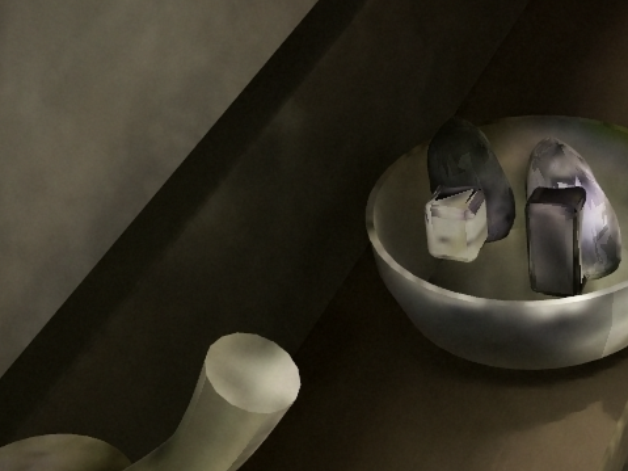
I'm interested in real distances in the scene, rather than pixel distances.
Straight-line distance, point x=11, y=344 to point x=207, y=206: 9.6 centimetres.
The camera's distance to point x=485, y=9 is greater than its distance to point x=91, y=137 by 27.7 centimetres.
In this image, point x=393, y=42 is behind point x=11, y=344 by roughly 20.1 centimetres.
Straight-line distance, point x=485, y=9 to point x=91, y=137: 32.5 centimetres.
